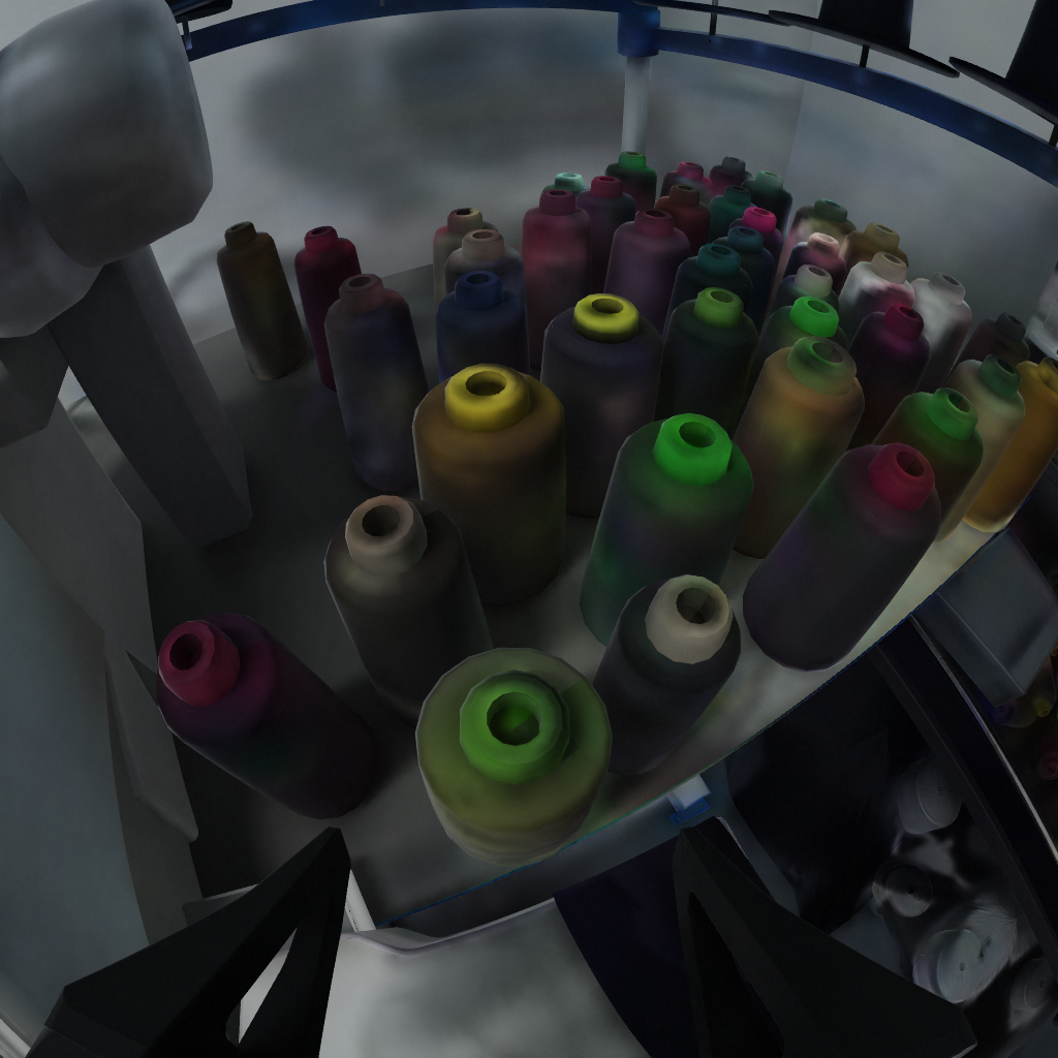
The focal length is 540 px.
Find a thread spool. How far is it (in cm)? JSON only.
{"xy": [376, 353], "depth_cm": 26.2}
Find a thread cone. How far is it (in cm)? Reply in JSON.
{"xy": [552, 730], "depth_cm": 12.4}
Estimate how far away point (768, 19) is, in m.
0.253
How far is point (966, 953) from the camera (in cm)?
56.5
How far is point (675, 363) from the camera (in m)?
0.275
